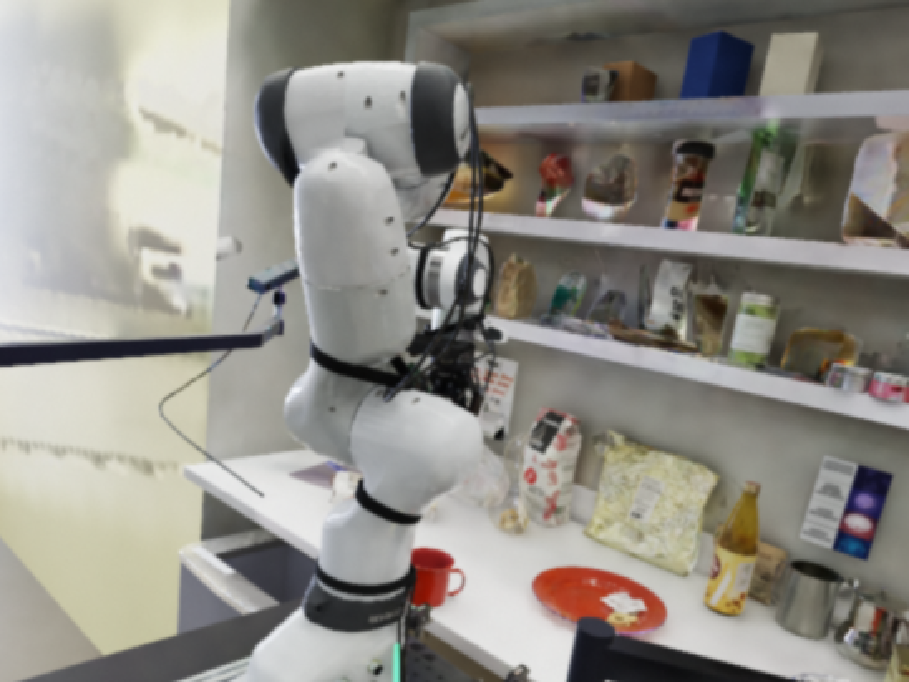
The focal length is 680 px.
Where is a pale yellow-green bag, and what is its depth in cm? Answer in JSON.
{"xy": [642, 480], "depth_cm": 159.2}
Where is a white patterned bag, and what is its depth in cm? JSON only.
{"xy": [558, 455], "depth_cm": 164.6}
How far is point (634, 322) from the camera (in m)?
1.616
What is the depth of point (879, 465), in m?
1.305
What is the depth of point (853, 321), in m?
1.314
